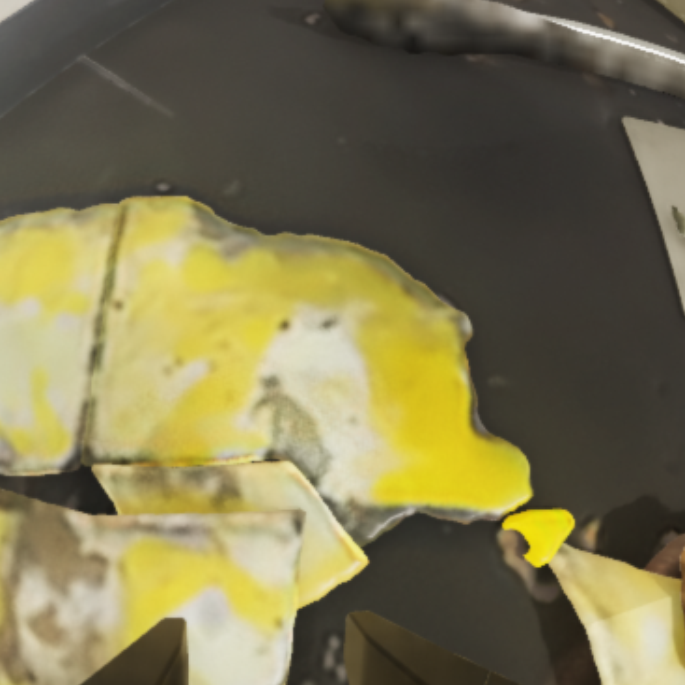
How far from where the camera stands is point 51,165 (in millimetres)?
224

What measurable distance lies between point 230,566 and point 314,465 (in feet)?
0.129

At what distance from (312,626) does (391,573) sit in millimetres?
28

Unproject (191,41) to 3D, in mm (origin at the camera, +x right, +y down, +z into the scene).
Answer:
(-65, -143, 257)

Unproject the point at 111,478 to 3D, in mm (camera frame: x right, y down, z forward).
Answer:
(-70, 40, 173)

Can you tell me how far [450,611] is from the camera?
17.0cm

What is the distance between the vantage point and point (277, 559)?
0.164 meters

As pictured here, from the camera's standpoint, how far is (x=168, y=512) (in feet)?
0.558

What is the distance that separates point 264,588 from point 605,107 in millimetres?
258

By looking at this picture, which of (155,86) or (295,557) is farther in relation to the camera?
(155,86)

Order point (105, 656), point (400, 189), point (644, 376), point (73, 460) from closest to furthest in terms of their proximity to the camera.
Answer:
1. point (105, 656)
2. point (73, 460)
3. point (644, 376)
4. point (400, 189)

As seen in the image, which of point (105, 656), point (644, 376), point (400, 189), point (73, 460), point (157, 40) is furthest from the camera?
point (157, 40)

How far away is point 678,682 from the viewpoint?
0.149 metres

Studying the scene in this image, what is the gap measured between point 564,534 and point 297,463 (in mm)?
87

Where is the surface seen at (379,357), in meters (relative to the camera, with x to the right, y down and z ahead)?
(0.012, 0.005, 0.196)

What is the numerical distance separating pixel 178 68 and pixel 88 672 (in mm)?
242

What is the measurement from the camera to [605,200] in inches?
9.39

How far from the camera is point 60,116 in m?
0.235

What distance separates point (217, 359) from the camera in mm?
191

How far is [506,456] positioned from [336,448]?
0.054 meters

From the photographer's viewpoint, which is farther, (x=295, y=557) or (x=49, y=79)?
(x=49, y=79)

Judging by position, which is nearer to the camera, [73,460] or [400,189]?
[73,460]

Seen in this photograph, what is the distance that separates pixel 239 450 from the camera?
17.9 centimetres
